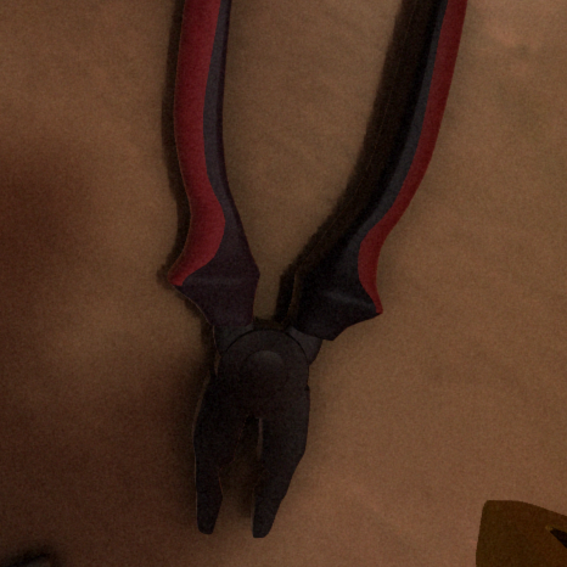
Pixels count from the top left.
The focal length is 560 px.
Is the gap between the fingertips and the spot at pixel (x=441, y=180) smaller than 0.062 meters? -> No.
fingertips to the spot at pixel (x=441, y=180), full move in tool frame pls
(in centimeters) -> Go 6.9 centimeters to the right, 1.6 centimeters up and 11.7 centimeters forward.
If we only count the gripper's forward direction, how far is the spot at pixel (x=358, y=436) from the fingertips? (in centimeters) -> The spot at pixel (x=358, y=436): 9.3 centimeters.
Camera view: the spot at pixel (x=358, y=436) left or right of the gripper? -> Looks like right.
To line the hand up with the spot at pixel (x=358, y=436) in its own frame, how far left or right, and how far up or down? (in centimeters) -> Aligning the claw with the spot at pixel (x=358, y=436) in gripper coordinates takes 4.3 centimeters to the right and 6.7 centimeters down.
